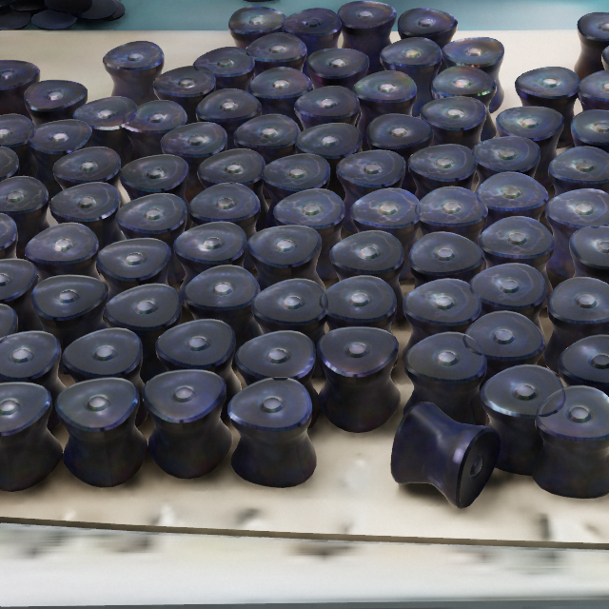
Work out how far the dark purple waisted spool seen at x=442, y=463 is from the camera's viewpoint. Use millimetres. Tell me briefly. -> Looks like 426 mm.
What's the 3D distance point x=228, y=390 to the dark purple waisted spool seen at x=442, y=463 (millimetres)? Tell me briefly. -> Roughly 73 mm.
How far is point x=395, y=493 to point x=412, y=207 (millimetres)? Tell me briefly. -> I'd say 111 mm.
